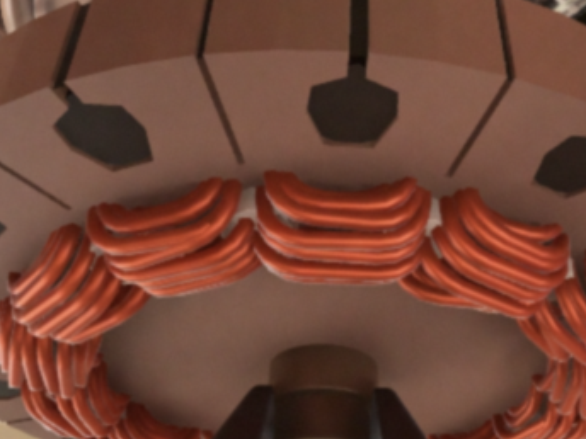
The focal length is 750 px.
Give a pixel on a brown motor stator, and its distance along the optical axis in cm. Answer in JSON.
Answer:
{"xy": [74, 159], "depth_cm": 8.3}

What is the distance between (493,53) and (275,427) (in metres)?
0.067

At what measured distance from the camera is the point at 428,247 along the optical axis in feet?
0.277

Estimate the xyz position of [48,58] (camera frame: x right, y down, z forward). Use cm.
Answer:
(-2.4, -1.6, 7.8)

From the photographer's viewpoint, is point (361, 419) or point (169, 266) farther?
point (361, 419)

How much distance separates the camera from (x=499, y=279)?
0.277 ft

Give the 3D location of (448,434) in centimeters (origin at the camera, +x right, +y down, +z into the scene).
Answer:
(3.0, 4.2, 14.0)

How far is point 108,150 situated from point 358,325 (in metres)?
0.045

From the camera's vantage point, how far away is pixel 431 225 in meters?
0.084

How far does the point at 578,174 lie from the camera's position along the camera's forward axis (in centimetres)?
8.1

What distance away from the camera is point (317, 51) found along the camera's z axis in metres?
0.069

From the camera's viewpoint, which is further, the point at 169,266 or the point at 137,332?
the point at 137,332

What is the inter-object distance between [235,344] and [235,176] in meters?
0.040

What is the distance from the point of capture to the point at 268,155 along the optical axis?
81mm

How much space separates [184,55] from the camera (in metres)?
0.071

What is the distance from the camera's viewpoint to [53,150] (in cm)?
8.2
